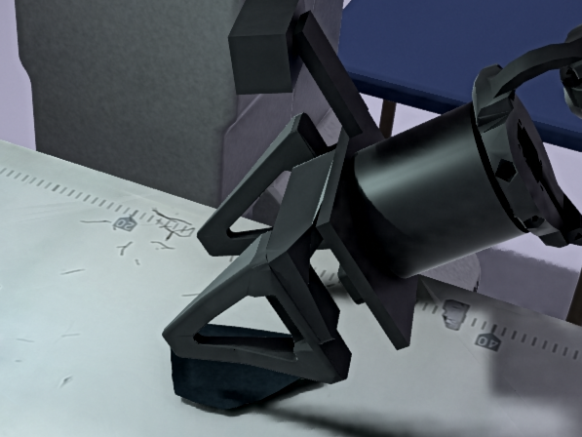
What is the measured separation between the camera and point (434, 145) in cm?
45.6

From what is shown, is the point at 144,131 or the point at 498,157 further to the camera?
the point at 144,131

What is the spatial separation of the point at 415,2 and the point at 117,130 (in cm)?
70.1

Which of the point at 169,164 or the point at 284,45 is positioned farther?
the point at 169,164

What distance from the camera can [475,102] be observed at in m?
0.446

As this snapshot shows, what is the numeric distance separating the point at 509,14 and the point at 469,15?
51 mm

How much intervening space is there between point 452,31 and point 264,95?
57.6 cm

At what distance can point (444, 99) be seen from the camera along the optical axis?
1309 millimetres

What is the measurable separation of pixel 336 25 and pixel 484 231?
0.749 metres

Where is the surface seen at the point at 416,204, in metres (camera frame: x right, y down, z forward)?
(0.049, -0.005, 0.456)

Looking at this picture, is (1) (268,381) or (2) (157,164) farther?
(2) (157,164)

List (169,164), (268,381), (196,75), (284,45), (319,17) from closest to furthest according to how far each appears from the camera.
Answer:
(284,45), (268,381), (196,75), (169,164), (319,17)

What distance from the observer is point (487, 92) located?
1.449ft

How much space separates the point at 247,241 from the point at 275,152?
0.051m

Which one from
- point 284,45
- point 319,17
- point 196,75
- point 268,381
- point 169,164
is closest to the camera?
point 284,45

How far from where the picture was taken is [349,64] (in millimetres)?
1344

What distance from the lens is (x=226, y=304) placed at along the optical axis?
18.46 inches

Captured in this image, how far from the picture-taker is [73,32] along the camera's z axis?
0.841 m

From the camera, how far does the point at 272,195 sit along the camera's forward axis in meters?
1.132

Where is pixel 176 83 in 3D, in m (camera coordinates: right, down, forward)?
(-0.082, -0.097, 0.830)

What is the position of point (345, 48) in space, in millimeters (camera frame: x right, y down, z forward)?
(63, -199, 1375)

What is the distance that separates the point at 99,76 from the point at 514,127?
1.517ft

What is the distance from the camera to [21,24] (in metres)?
0.856
